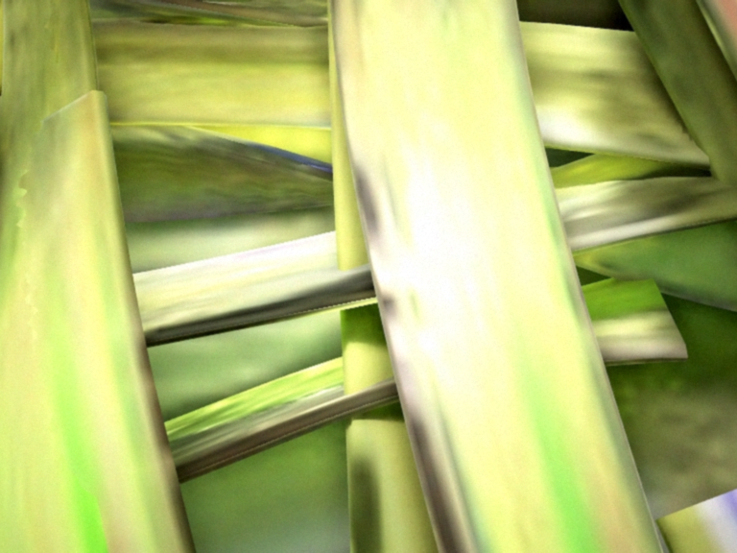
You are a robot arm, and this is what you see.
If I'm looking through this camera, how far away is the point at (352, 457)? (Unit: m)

0.169 metres.

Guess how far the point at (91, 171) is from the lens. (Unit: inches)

6.9 inches.

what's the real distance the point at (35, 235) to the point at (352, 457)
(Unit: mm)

67 millimetres.

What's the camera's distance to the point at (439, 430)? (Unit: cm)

15.6 centimetres.

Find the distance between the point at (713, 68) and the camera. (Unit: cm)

17.1 centimetres.

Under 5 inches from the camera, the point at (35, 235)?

Nope.

